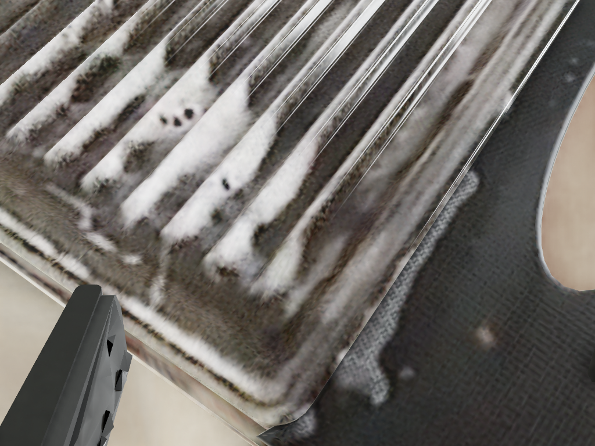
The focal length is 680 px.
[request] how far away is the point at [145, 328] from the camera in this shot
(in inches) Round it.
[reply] 5 in
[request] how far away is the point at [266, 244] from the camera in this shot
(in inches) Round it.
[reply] 5 in
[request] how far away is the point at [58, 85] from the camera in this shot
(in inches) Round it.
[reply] 6 in
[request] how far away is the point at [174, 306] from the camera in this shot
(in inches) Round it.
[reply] 5 in
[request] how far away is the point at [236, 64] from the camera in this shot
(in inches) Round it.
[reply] 6 in
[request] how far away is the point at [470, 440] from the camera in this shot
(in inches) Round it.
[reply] 5 in
